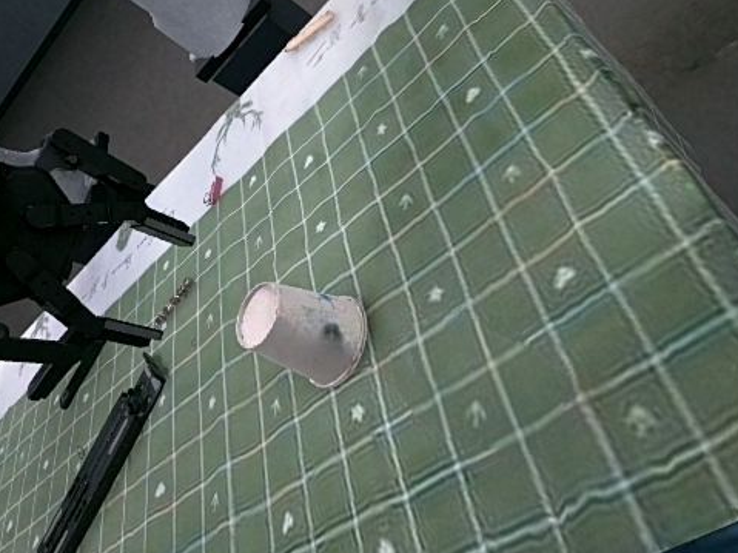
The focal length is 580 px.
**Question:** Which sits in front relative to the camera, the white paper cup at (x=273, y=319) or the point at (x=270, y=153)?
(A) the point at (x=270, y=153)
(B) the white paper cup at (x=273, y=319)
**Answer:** (B)

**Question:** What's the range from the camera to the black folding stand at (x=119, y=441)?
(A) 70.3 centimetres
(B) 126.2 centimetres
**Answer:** (A)

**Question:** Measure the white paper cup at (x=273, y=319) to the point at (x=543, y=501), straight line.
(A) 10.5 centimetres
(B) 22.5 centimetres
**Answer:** (B)

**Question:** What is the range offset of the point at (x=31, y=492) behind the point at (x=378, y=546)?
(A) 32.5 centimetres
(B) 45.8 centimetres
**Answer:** (B)

